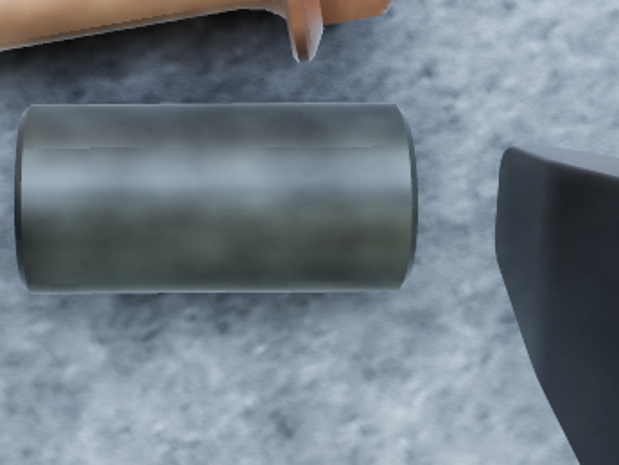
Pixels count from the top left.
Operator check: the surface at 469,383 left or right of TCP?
Right
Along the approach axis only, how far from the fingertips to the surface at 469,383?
1.5 centimetres
